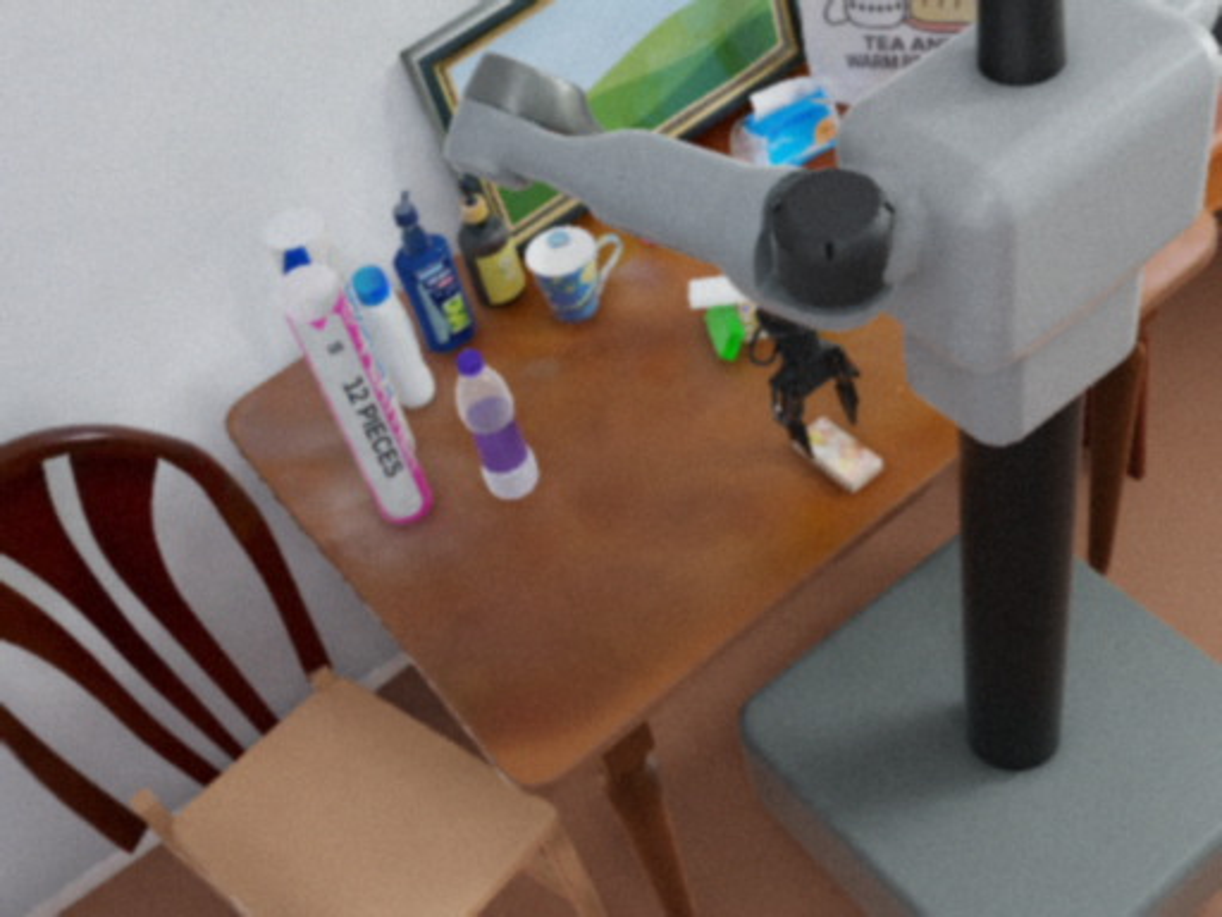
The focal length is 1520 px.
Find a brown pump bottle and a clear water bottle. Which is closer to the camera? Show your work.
Brown pump bottle: at (504, 285), depth ≈ 207.9 cm
Clear water bottle: at (492, 419), depth ≈ 177.3 cm
Comparison: 177.3 < 207.9
Closer: clear water bottle
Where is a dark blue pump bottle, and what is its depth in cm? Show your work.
Location: (442, 333)
Edges: (398, 281), (453, 262)
Size in the image = √((453 - 398)² + (281 - 262)²) = 58 px
True size ≈ 7.6 cm
Depth = focal length × true size / size in the image = 1520 × 7.6 / 58 = 199.2 cm
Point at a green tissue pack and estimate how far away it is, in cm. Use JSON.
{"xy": [721, 337], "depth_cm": 196.3}
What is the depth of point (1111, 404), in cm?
218.2
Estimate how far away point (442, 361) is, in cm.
207.1
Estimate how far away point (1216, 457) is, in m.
2.635
